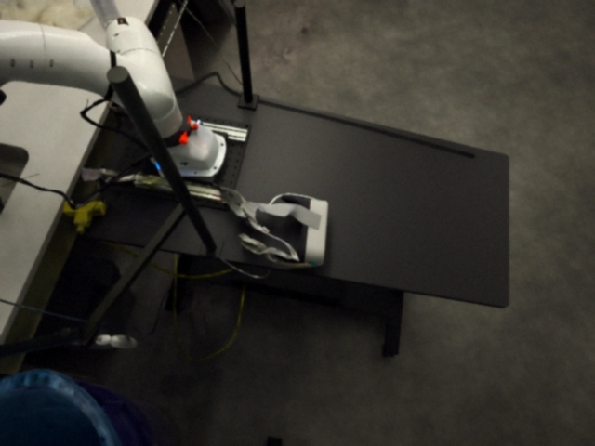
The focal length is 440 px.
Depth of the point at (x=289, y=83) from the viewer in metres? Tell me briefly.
About 2.54 m.
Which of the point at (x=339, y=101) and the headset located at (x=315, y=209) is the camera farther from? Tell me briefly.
the point at (x=339, y=101)
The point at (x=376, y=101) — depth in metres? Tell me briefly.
Close to 2.52 m.
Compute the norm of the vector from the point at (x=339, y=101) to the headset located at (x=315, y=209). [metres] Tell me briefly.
Roughly 1.49 m in a straight line.
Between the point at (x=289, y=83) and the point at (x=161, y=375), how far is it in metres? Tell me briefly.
About 1.69 m apart.
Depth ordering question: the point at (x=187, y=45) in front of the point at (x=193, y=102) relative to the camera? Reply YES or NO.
NO
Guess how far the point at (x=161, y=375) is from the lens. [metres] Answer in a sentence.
The depth is 1.91 m.
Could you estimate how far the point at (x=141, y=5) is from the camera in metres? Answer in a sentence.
It's about 1.57 m away.
